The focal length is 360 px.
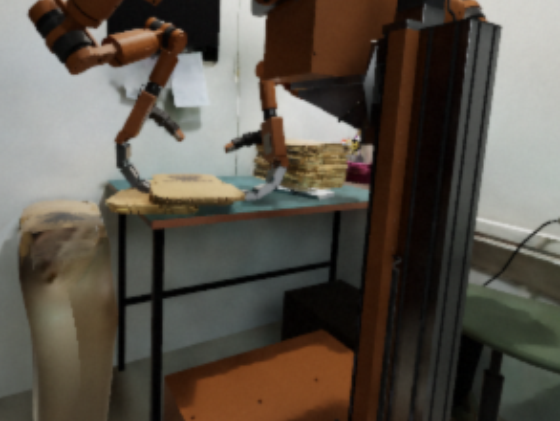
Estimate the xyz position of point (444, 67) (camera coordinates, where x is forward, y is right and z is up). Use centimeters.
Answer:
(56.5, 24.1, 22.0)

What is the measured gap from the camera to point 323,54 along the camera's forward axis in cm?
64.6

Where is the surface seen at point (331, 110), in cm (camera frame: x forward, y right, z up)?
(72.4, 9.7, 20.6)

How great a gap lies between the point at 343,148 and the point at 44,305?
112.5 cm

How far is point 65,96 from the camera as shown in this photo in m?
1.137

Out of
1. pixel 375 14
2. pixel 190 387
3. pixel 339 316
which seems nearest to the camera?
pixel 375 14

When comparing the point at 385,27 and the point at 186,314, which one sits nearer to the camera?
the point at 385,27

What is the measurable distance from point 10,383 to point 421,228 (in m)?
1.487

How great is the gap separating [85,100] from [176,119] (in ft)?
1.170

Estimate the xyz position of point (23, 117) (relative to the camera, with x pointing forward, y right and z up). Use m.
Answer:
(1.077, -0.867, 0.315)

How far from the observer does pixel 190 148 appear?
146.4 centimetres

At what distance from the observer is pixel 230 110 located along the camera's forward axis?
1535 mm

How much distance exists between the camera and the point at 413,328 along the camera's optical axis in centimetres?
66.5

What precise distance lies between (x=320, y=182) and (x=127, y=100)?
798 mm

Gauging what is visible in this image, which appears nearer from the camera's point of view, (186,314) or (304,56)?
(304,56)

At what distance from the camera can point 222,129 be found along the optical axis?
153.4 centimetres

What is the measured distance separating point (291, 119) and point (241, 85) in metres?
0.323

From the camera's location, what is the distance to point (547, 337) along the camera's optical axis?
1.073 metres

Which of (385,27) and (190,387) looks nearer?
(385,27)

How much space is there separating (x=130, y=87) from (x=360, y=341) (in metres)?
1.133

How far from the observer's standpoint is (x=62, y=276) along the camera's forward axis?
90.7 centimetres

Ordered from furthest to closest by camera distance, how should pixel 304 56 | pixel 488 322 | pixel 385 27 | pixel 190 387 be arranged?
pixel 488 322 > pixel 190 387 > pixel 304 56 > pixel 385 27

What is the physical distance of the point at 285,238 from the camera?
1.899 metres
